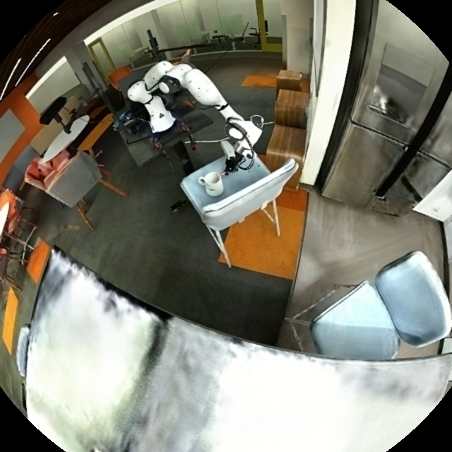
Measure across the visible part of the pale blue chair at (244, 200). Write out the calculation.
Physical size ≈ 46.0 cm
Opposite edges: (204, 224), (298, 168)
Size in the image = √((298 − 204)² + (224 − 168)²) = 109 px
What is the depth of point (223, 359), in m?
0.409
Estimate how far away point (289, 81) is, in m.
1.909
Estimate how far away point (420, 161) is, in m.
0.748
